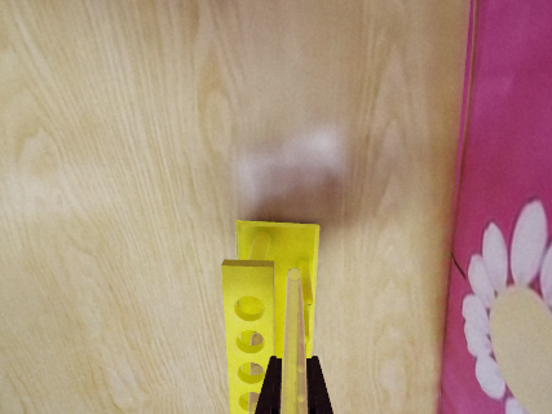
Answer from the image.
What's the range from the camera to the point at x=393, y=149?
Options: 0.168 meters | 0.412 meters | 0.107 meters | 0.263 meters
0.263 meters
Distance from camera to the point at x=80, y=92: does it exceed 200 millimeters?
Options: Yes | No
Yes
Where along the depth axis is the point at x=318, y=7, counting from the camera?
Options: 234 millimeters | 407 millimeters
234 millimeters
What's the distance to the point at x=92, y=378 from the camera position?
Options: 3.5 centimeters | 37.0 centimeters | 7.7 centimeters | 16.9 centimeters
37.0 centimeters
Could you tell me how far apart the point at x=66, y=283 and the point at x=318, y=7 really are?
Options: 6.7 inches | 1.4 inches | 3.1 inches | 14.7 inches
14.7 inches
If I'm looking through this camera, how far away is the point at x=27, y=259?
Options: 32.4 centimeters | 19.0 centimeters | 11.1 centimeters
32.4 centimeters
